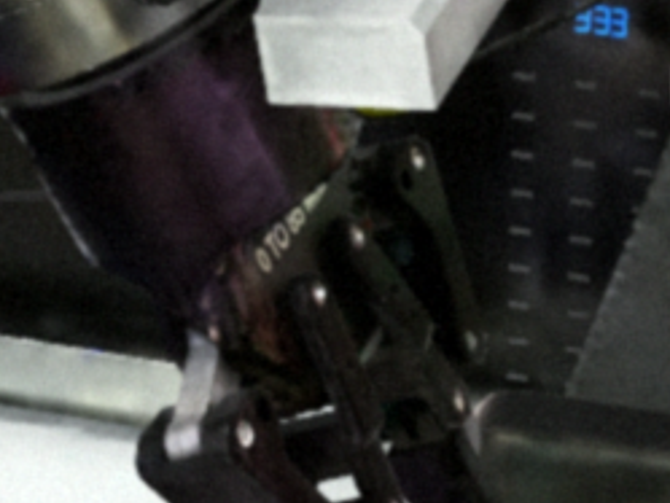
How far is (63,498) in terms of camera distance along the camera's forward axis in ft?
5.846

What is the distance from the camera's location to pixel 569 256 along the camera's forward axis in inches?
65.70

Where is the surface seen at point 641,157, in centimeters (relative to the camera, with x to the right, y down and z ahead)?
(14.1, -4.3, 162.7)

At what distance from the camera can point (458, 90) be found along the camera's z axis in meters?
1.636

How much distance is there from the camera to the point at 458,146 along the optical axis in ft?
5.423

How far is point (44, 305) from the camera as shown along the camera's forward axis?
1.776 m

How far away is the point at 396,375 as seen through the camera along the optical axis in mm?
869

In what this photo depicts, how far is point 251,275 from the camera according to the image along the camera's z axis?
0.816 meters

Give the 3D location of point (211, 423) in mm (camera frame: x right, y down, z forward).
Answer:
(-28, 39, 795)

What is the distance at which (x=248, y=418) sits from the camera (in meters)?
0.798

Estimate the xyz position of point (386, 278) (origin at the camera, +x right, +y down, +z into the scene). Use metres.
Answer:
(0.012, 0.007, 0.854)

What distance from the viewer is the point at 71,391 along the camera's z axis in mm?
1800
